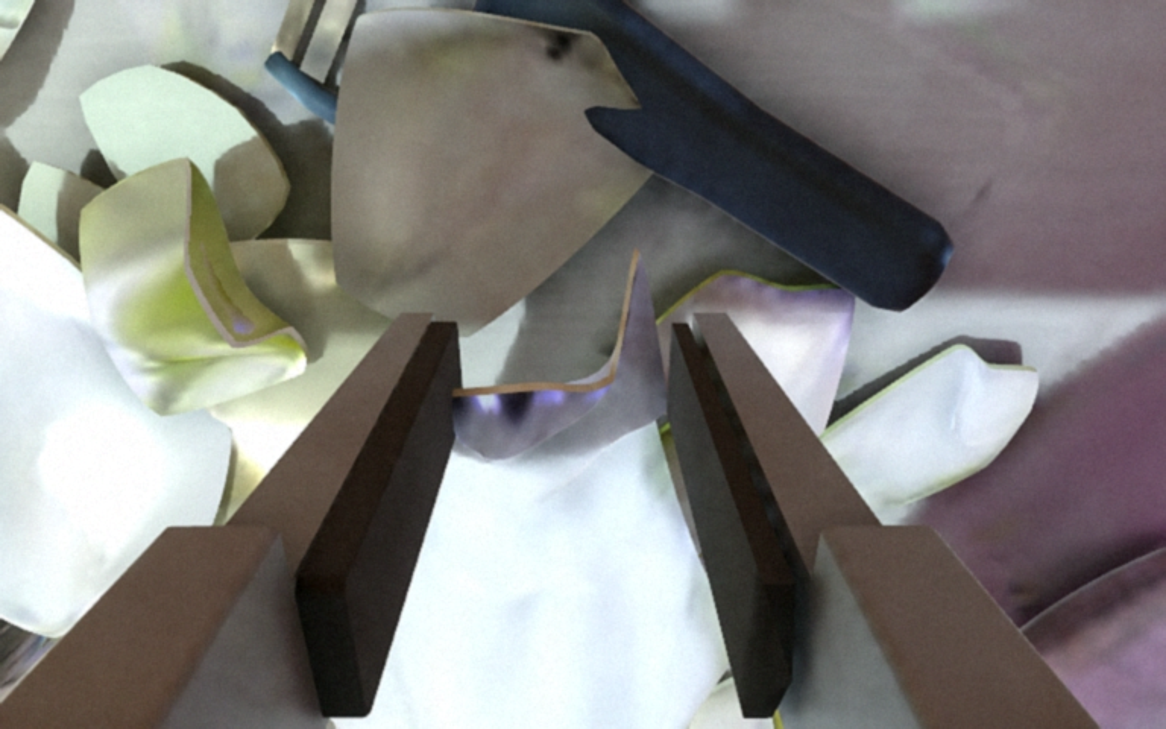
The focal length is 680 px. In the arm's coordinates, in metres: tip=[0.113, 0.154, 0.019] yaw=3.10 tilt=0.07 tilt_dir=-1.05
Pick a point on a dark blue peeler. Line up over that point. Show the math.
Dark blue peeler: pixel (749, 183)
Where the gripper would land: (580, 255)
Gap right in the image ≈ 0.031 m
Gap up in the image ≈ 0.016 m
Image right, in the arm's axes = (cos(yaw), sin(yaw)) = (cos(3.10), sin(3.10)) = (-0.999, 0.042)
Image up, in the arm's axes = (-sin(yaw), cos(yaw)) = (-0.042, -0.999)
Move = gap right × image right + gap up × image up = 0.031 × (-0.999, 0.042) + 0.016 × (-0.042, -0.999) = (-0.032, -0.015) m
Goal = tip + move = (0.113, 0.154) + (-0.032, -0.015) = (0.081, 0.139) m
Length of the move = √((-0.032)² + (-0.015)²) = 0.035 m
Lined up before the move (within 0.02 m)? 0.035 ≥ 0.02, so no
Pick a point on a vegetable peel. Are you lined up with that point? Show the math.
Vegetable peel: pixel (946, 413)
Where the gripper would land: (580, 255)
Gap right in the image ≈ 0.080 m
Gap up in the image ≈ -0.033 m
Image right, in the arm's axes = (cos(yaw), sin(yaw)) = (cos(3.10), sin(3.10)) = (-0.999, 0.042)
Image up, in the arm's axes = (-sin(yaw), cos(yaw)) = (-0.042, -0.999)
Move = gap right × image right + gap up × image up = 0.080 × (-0.999, 0.042) + (-0.033) × (-0.042, -0.999) = (-0.079, 0.036) m
Goal = tip + move = (0.113, 0.154) + (-0.079, 0.036) = (0.034, 0.190) m
Length of the move = √((-0.079)² + 0.036²) = 0.087 m
Lined up (within 0.02 m)? 0.087 ≥ 0.02, so no
